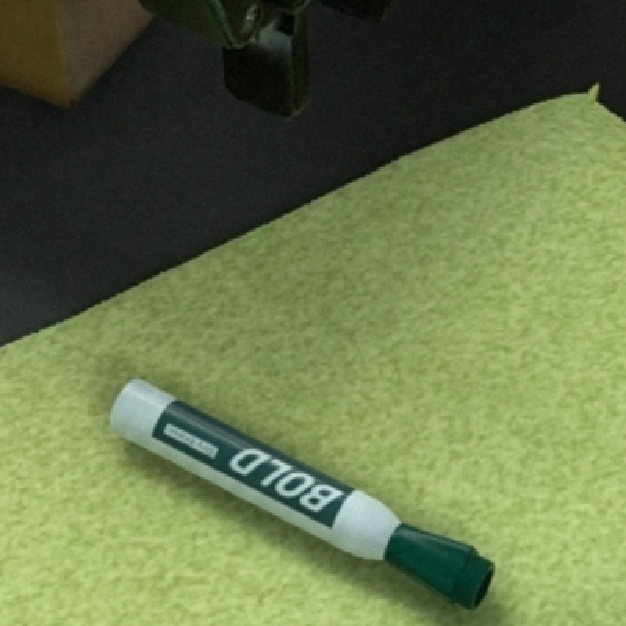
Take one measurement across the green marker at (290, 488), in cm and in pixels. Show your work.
Actual size ~ 9.4 cm
Edge pixels: (115, 400), (389, 539)
Apparent size = sqrt((389 - 115)**2 + (539 - 400)**2) = 307 px
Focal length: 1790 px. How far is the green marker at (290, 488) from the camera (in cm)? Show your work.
Depth = focal length * actual size / apparent size = 1790 * 9.4 / 307 = 54.8 cm
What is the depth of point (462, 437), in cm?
54.9
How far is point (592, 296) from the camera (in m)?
0.583
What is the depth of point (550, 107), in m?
0.645
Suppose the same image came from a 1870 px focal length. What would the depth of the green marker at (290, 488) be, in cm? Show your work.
Depth = focal length * actual size / apparent size = 1870 * 9.4 / 307 = 57.3 cm
